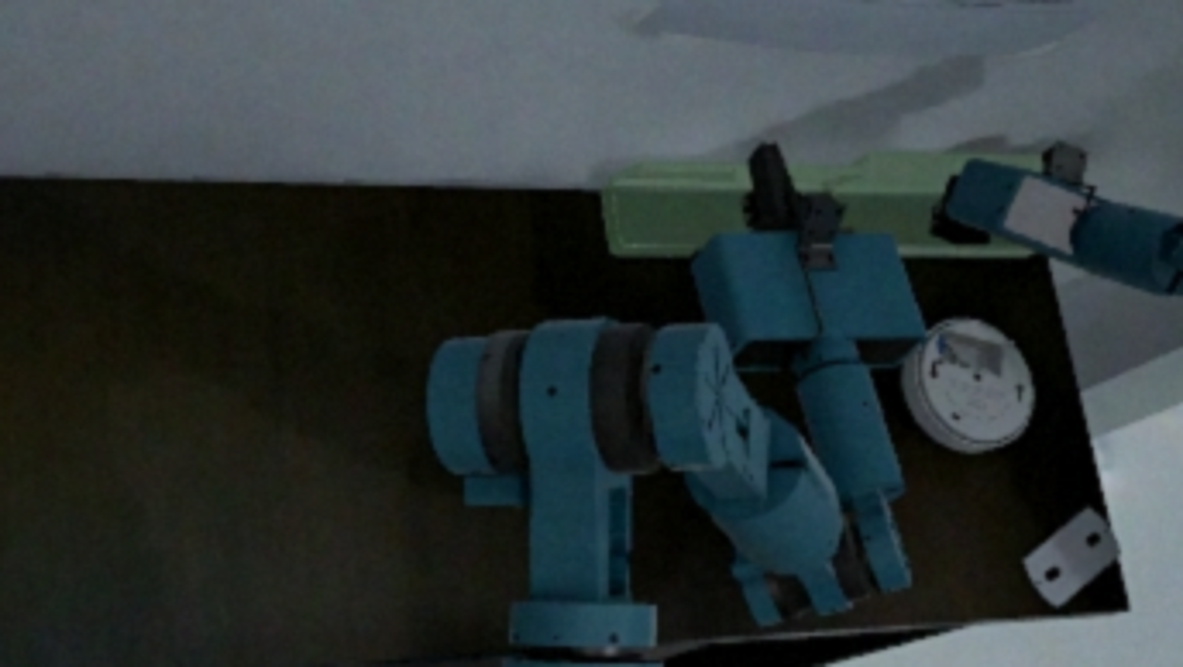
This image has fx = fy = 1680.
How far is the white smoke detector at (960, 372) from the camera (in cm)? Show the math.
True size ≈ 9.9 cm
Edge pixels: (938, 327), (997, 446)
Size in pixels = sqrt((997 - 938)^2 + (446 - 327)^2) = 133 px
Depth = focal length * true size / size in pixels = 1680 * 9.9 / 133 = 125.1 cm
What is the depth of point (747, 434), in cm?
89.9
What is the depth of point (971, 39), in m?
1.082
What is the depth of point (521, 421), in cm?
86.5
